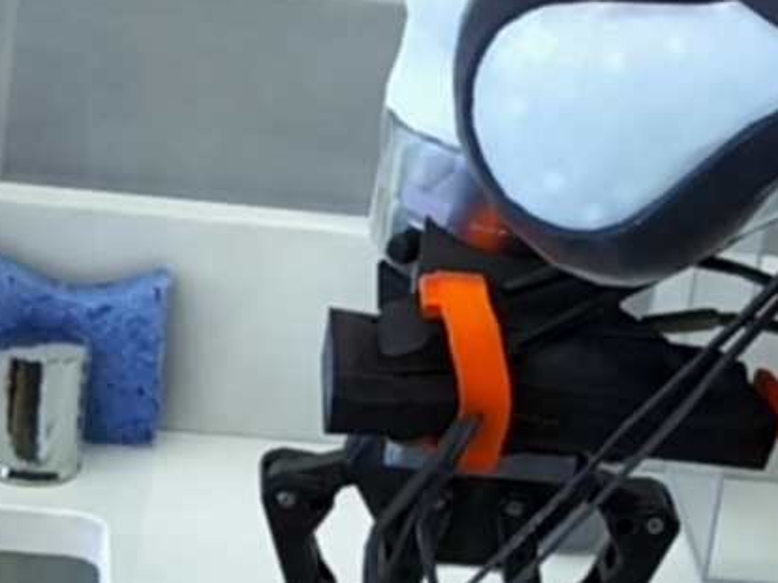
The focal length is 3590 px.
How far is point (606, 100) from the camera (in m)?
0.95
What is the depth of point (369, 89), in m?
1.55
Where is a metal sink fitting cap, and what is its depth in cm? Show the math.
Position in the image: (29, 424)
Edges: (30, 486), (40, 327)
Span in pixels = √((40 - 30)² + (486 - 327)²) = 159 px
Actual span ≈ 6.8 cm
Distance from the camera = focal length × actual span / span in pixels = 3590 × 6.8 / 159 = 153.5 cm
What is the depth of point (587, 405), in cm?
106.2
